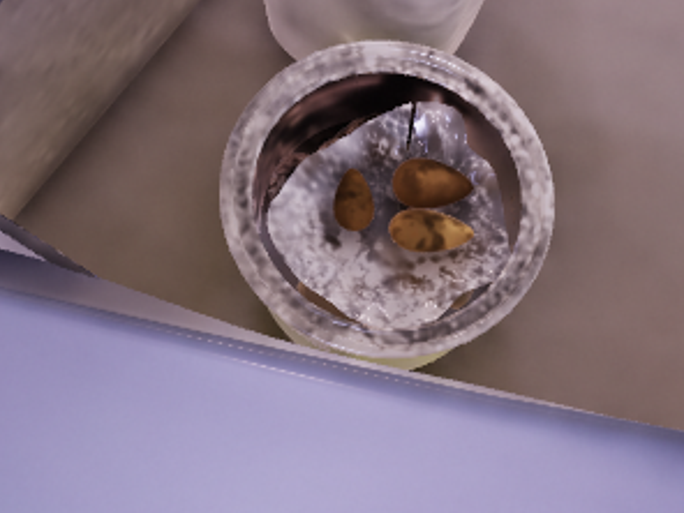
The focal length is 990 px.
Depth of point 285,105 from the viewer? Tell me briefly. About 0.26 m.
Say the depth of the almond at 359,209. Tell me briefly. Around 0.26 m.
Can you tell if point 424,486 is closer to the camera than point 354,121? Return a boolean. True
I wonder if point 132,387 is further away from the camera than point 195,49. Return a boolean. False
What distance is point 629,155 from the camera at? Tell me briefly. The camera is 0.32 m from point 629,155.
